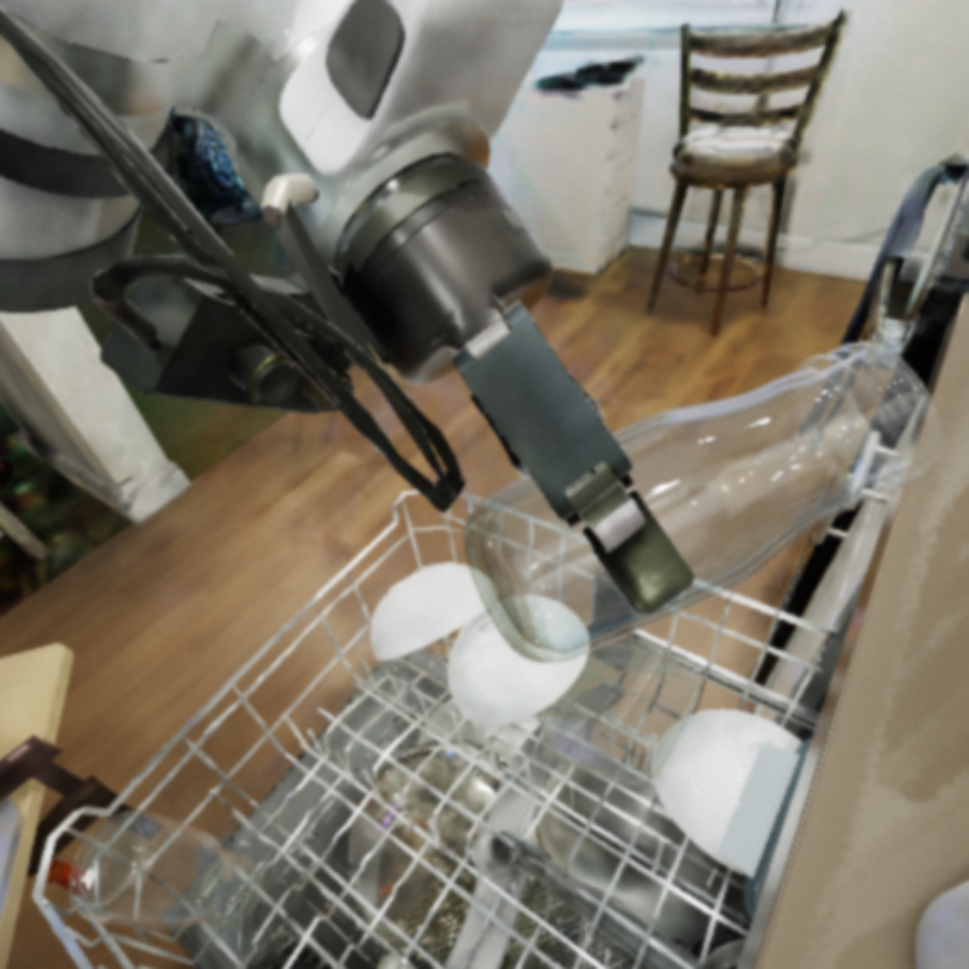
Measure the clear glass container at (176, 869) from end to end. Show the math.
Real size ≈ 16.8 cm
Edges: (75, 861), (261, 884)
Size in the image = √((261 − 75)² + (884 − 861)²) = 187 px
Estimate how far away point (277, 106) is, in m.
0.20
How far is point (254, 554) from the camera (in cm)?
170.6
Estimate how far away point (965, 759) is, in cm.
29.0
